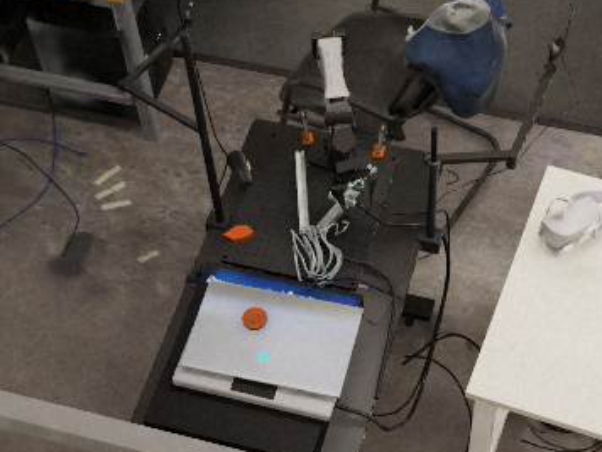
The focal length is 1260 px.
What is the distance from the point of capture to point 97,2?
4075 millimetres

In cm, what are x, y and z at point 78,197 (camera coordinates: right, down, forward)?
(-78.7, -10.1, 447.5)

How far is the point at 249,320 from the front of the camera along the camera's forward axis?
121.97 inches

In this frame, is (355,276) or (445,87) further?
(445,87)

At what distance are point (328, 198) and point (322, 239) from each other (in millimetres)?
137

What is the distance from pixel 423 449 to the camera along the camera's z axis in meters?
3.83

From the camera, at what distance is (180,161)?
14.902 feet

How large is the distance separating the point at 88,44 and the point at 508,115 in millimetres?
1515

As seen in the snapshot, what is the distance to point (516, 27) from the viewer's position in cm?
482.9

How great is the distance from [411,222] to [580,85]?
4.965ft

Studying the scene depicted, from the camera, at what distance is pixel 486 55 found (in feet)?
11.57

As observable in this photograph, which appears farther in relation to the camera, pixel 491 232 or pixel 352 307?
pixel 491 232

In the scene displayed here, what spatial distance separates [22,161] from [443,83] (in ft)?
5.77

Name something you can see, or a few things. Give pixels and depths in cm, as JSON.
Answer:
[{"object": "blue cloth", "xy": [474, 39], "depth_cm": 348.0}, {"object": "silver laptop", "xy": [218, 359], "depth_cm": 304.8}]

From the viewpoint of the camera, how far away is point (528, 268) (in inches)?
130.57

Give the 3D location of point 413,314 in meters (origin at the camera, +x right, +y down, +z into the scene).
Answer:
(0.359, 0.280, 4.000)

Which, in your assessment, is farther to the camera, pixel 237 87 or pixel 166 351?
pixel 237 87

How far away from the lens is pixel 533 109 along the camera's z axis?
321.3cm
